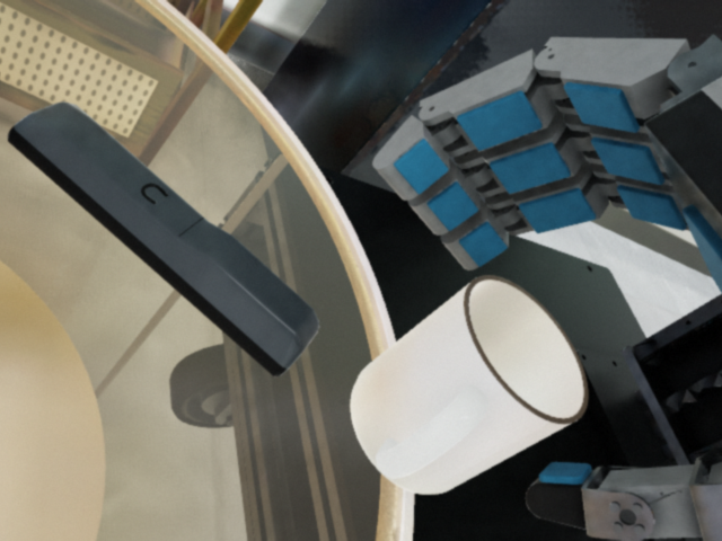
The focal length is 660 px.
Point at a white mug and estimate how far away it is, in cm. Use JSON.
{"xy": [413, 417], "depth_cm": 30.9}
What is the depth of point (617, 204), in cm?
32.2
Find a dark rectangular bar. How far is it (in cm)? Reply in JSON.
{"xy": [114, 179], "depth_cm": 32.1}
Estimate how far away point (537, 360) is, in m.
0.344
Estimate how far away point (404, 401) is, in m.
0.312
